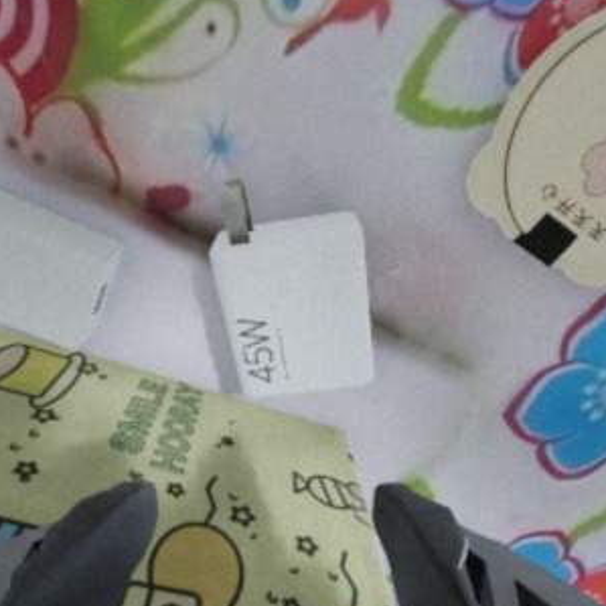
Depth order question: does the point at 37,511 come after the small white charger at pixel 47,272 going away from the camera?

No

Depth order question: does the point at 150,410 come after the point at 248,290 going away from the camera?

Yes

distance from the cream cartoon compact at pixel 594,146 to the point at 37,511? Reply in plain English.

Measured in 3D, the distance from the cream cartoon compact at pixel 594,146 to the point at 37,511 is 18.9 cm.

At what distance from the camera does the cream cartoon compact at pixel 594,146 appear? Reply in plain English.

The distance between the lens and the cream cartoon compact at pixel 594,146 is 14.6 cm.

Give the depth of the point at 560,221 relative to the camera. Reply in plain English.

The distance between the lens and the point at 560,221 is 15.5 cm.

